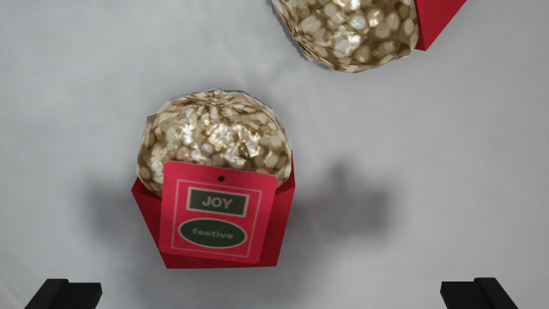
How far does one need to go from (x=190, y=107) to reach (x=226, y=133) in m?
0.02

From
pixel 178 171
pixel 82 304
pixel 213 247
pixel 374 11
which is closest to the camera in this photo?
pixel 82 304

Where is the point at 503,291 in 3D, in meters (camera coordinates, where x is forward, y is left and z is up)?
(0.105, -0.049, -0.029)

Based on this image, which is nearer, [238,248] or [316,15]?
[316,15]

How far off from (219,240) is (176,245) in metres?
0.02

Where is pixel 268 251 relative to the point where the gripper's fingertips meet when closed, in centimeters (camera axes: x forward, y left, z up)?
(12.0, 0.2, -1.6)

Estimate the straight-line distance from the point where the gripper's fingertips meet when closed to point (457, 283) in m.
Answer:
0.04

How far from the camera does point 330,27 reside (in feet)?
0.65

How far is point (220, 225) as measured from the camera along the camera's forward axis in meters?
0.23

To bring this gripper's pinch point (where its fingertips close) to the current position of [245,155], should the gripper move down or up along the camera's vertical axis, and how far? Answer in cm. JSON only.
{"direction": "up", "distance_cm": 3.2}

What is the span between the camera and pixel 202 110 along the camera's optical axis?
0.698 ft

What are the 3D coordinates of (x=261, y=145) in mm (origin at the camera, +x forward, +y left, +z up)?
(216, 6, 4)

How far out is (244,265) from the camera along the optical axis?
25.0 cm

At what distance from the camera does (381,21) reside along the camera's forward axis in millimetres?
196

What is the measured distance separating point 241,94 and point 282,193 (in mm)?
49

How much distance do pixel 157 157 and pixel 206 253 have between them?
0.187 ft

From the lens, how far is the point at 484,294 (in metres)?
0.10

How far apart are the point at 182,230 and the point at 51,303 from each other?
132 millimetres

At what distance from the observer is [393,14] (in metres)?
0.20

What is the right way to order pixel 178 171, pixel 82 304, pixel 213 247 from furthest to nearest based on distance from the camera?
pixel 213 247
pixel 178 171
pixel 82 304

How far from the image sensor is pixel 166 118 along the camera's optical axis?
0.705ft

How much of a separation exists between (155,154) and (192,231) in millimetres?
42

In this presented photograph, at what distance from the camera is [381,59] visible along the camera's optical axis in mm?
205

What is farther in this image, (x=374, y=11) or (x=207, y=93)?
(x=207, y=93)

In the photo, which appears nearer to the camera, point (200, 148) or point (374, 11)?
point (374, 11)

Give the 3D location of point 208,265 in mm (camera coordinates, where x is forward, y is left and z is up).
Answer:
(250, 33, -56)

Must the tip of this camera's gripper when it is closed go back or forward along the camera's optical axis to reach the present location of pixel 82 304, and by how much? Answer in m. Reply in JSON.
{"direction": "back", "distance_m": 0.023}
